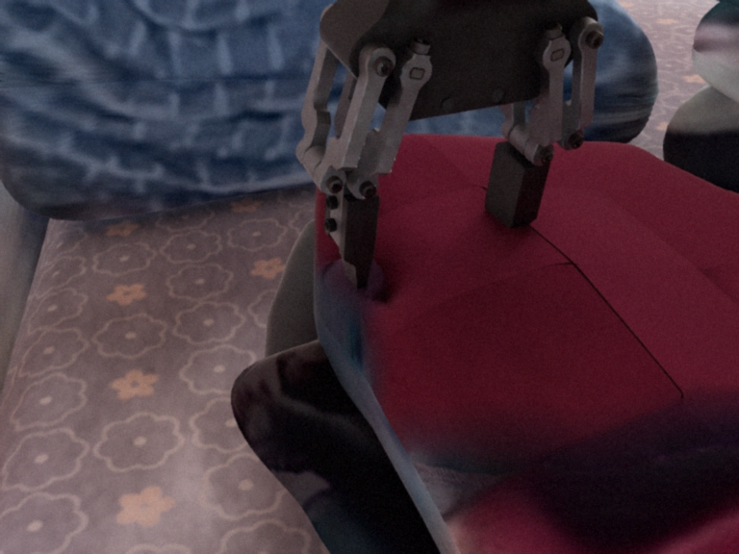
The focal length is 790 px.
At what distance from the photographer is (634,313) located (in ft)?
0.945

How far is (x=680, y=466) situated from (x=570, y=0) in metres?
0.151

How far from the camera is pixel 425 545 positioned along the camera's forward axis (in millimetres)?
295

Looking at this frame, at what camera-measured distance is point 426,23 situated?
0.788 feet

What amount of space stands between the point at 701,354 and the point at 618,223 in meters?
0.092

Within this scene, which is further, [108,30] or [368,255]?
[108,30]

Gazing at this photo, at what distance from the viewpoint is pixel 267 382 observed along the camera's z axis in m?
0.324

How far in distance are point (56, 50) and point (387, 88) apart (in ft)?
1.201

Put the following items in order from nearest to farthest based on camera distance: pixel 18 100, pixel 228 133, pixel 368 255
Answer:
pixel 368 255, pixel 18 100, pixel 228 133

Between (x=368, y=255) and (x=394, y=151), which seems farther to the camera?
(x=368, y=255)

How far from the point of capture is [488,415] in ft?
0.830

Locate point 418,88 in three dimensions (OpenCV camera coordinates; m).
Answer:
(0.015, -0.059, 0.246)

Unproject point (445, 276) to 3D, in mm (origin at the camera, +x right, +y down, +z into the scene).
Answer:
(28, 0, 293)

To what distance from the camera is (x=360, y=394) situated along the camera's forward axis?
12.14 inches

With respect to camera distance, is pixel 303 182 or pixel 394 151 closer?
pixel 394 151

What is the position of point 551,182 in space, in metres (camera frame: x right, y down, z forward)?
(0.086, -0.045, 0.374)

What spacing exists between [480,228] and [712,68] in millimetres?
335

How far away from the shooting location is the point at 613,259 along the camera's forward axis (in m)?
0.319

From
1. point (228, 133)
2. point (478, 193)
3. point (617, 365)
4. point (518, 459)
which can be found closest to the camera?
point (518, 459)

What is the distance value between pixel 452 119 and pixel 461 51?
38.3cm

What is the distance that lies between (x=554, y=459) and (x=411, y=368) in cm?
5.6

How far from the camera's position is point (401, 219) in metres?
0.330

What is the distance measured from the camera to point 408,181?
13.82 inches
